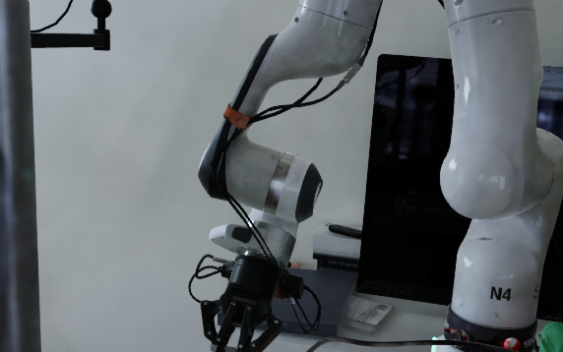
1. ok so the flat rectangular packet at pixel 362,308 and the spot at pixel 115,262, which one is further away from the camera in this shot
The spot at pixel 115,262
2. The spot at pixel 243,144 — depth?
Approximately 101 centimeters
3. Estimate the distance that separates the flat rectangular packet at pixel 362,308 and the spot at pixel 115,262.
Approximately 81 centimeters
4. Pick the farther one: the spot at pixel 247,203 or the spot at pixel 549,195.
The spot at pixel 247,203
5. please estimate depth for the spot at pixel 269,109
Approximately 99 centimeters
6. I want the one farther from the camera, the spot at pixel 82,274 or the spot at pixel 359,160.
The spot at pixel 82,274
